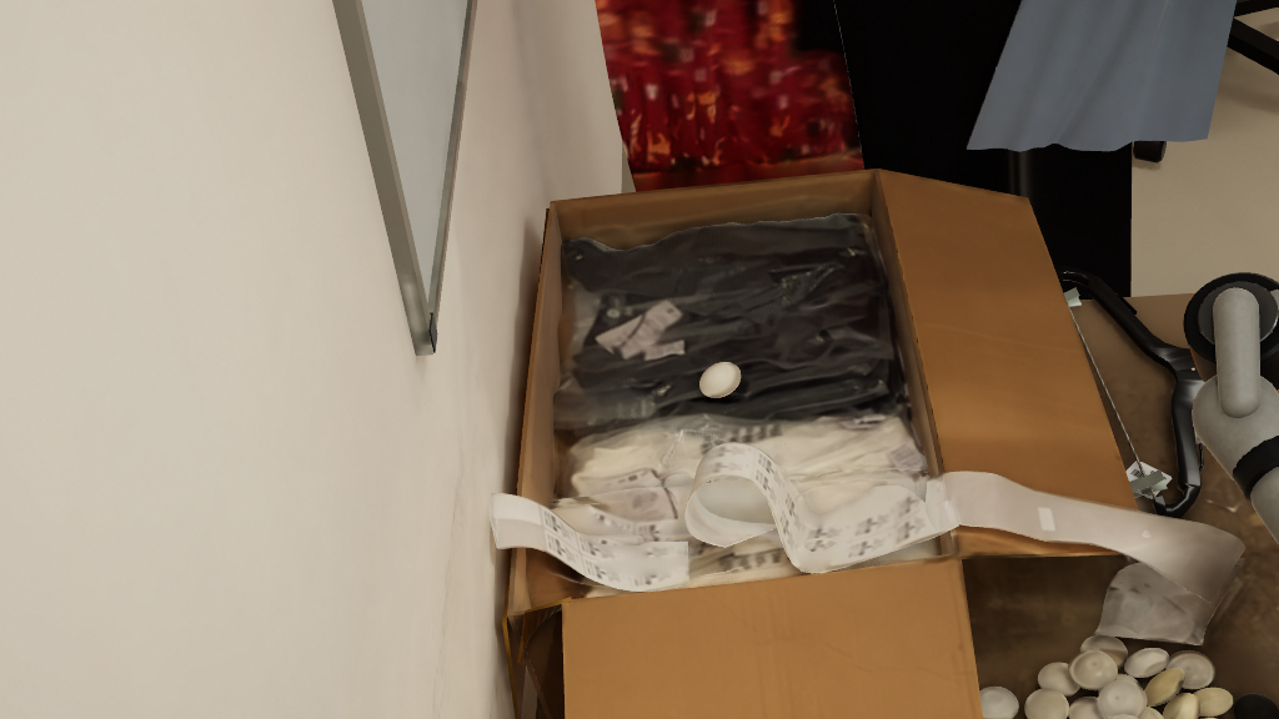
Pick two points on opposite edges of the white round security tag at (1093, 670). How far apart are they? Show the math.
Real size ~ 4.5 cm
Edge pixels: (1068, 670), (1117, 670)
Size in the image = 1117 - 1068 = 49 px
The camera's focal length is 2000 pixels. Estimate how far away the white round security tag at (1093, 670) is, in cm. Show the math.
Depth = focal length * real size / size in the image = 2000 * 4.5 / 49 = 183.7 cm
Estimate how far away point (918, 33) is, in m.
2.21
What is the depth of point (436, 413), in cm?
160.8
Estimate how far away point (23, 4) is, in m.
0.77
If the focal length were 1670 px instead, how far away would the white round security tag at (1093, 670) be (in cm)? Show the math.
Depth = focal length * real size / size in the image = 1670 * 4.5 / 49 = 153.4 cm
